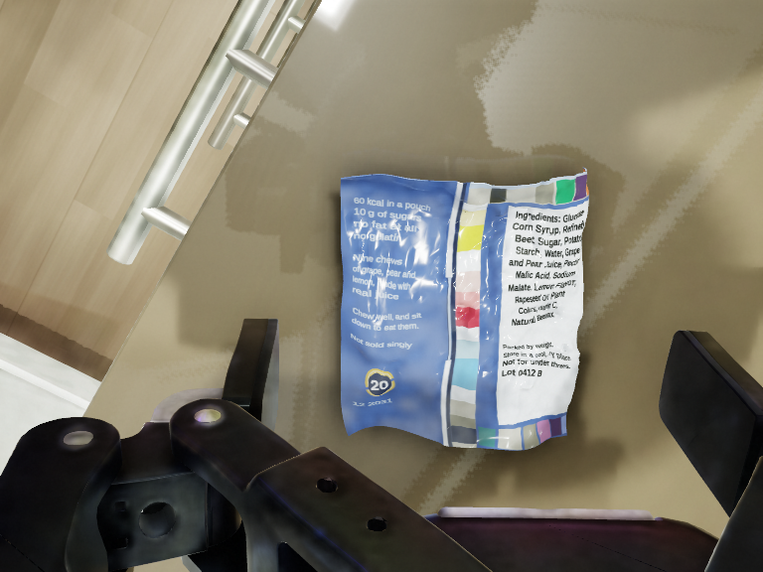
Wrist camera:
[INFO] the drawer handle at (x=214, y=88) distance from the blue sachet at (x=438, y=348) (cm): 15.6
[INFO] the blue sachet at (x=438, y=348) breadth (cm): 6.4
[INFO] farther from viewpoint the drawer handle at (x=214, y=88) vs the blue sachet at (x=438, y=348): drawer handle
